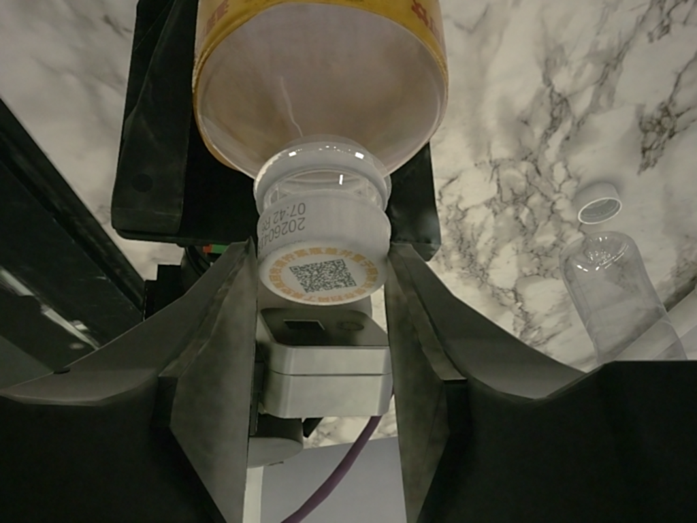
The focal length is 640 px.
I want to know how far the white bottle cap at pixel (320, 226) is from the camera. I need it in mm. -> 130 millimeters
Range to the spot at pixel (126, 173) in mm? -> 203 millimeters
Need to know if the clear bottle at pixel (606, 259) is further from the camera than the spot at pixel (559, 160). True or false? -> true
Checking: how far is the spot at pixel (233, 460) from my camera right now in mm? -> 114 millimeters
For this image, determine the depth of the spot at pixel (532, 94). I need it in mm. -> 373 millimeters
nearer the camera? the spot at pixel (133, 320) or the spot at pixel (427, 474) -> the spot at pixel (427, 474)
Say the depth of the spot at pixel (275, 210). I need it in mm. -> 137 millimeters
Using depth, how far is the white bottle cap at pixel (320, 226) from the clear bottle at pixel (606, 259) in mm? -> 418 millimeters
